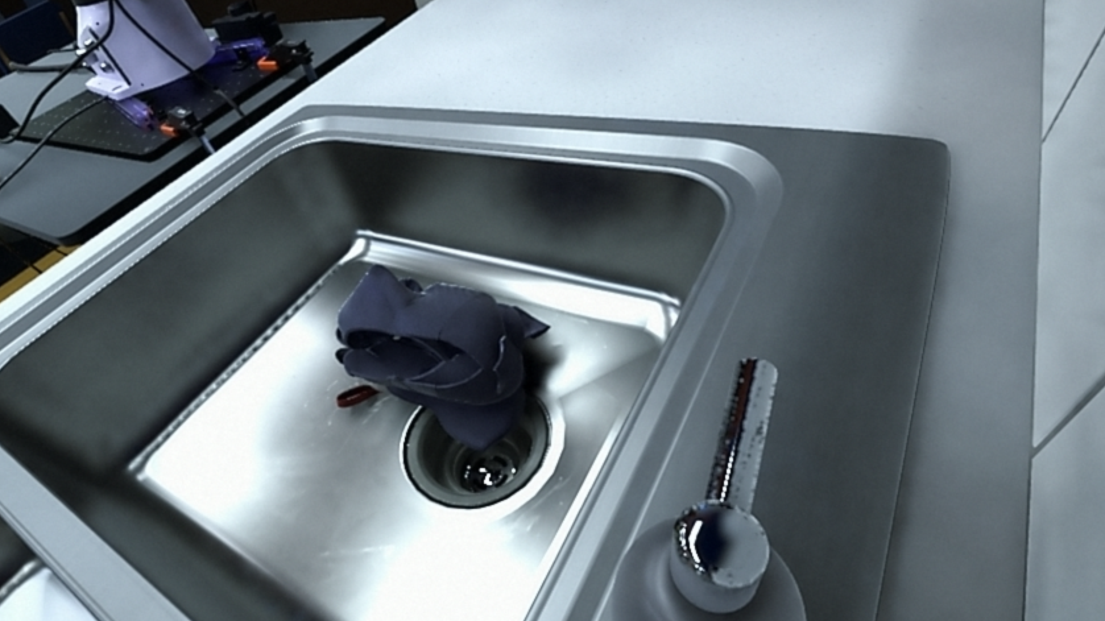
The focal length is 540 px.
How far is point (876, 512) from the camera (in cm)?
18.3
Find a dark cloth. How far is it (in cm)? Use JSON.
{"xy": [467, 340], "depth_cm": 35.1}
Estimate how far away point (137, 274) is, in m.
0.45
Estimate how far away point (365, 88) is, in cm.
57.5
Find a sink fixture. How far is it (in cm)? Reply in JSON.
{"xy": [732, 558], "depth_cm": 12.2}
